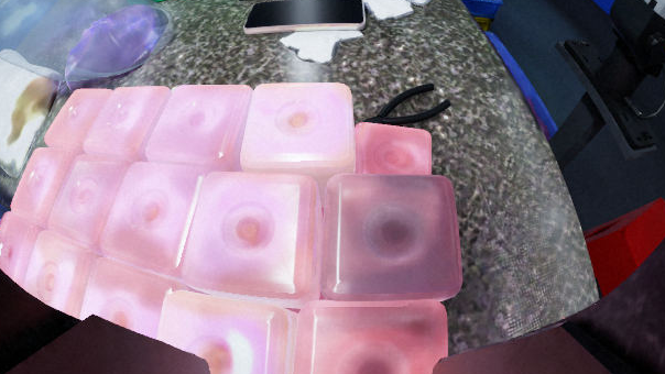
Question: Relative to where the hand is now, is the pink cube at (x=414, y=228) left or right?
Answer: Right.

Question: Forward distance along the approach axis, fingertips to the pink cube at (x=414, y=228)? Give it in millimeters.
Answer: 48 millimetres.

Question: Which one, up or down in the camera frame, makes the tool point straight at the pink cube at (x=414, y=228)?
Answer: Up.

